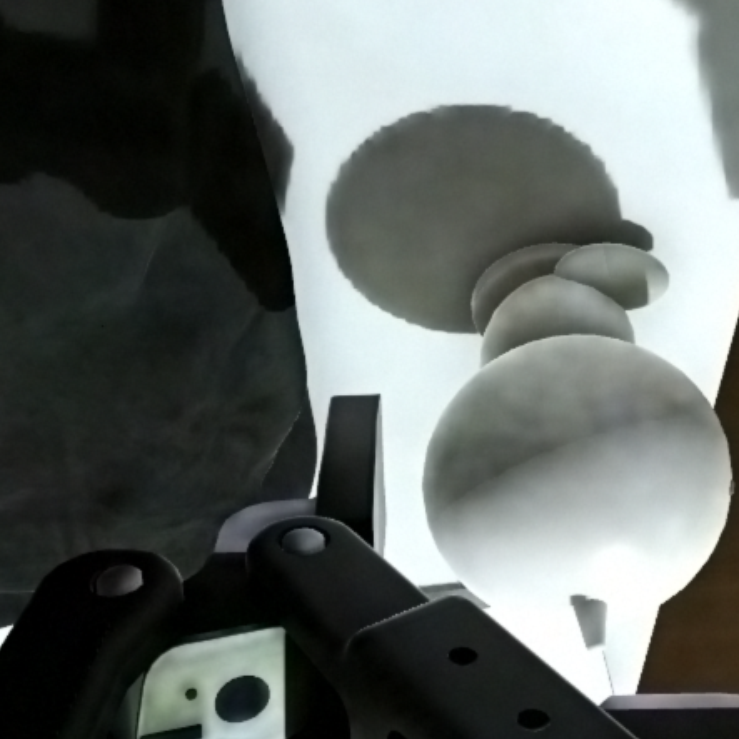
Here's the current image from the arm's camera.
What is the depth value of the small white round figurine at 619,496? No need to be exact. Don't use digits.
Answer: Fifteen centimetres.
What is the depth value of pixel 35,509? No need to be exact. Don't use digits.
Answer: Twenty-two centimetres.
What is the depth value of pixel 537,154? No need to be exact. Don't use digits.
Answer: Seventeen centimetres.
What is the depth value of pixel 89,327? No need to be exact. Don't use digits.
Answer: Eighteen centimetres.
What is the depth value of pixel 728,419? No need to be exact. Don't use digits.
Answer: Sixty-eight centimetres.
